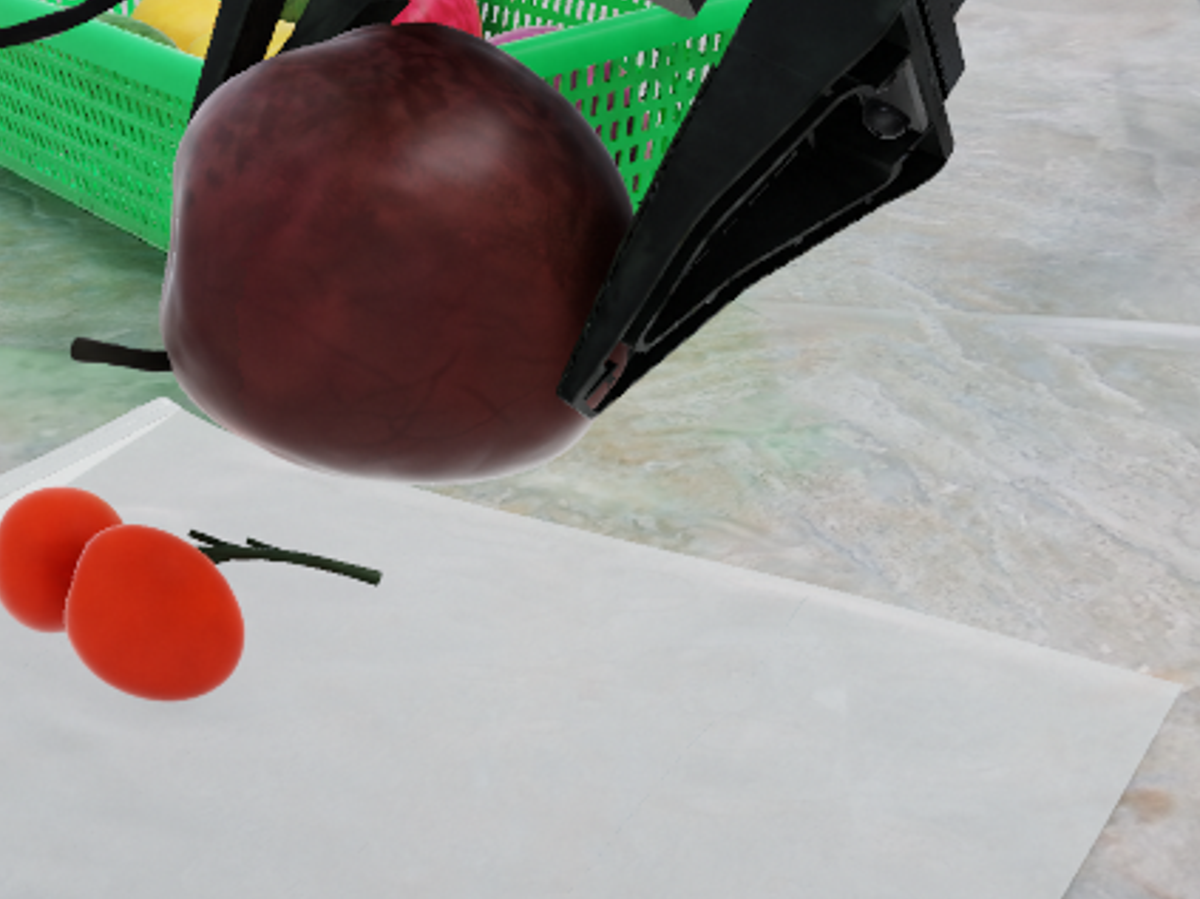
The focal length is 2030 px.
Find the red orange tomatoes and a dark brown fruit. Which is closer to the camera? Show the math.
Red orange tomatoes: pixel (140, 591), depth ~ 46.7 cm
Dark brown fruit: pixel (441, 236), depth ~ 30.2 cm
Comparison: 30.2 < 46.7
Answer: dark brown fruit
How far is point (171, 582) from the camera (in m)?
0.47
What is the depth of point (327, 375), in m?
0.30
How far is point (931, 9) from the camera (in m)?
0.30
